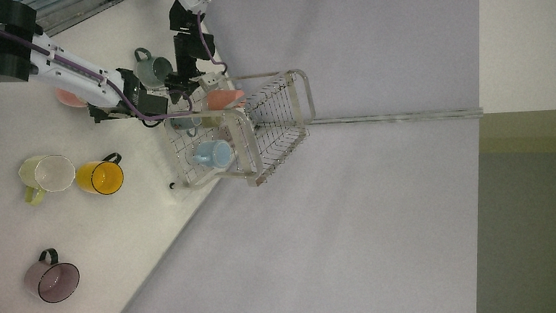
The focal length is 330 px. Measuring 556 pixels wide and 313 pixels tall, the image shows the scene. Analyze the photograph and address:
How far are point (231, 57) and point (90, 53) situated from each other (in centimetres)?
63.7

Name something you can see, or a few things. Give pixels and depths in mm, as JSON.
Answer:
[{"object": "mauve cup", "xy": [51, 276], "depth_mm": 827}, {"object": "light green cup", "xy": [51, 178], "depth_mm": 807}, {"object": "dark grey green cup", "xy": [161, 67], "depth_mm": 1077}, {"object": "light blue cup", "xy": [216, 157], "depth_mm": 1143}, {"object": "yellow cup", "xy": [102, 183], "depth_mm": 935}, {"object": "silver dish rack", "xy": [232, 115], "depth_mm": 837}]

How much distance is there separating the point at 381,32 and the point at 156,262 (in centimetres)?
109.7

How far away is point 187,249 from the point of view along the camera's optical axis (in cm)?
115.4

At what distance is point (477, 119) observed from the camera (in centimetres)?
114.4

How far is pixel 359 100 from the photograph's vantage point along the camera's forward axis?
4.343 ft

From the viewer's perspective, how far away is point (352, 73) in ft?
4.127

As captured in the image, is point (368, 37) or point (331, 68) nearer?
point (368, 37)

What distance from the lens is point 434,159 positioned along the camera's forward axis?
1.069 meters

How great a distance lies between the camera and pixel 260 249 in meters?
1.036

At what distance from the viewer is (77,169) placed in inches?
34.86

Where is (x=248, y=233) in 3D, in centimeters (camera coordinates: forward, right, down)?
(110.8, -9.9, 26.1)

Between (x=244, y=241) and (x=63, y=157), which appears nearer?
(x=63, y=157)

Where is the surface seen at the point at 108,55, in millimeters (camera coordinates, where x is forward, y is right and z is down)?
(960, -495, -296)

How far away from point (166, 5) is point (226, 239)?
0.834 m

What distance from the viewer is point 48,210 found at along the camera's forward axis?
82.6 cm

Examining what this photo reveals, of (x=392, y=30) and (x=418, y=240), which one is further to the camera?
(x=392, y=30)

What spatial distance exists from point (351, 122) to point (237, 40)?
1.938 ft
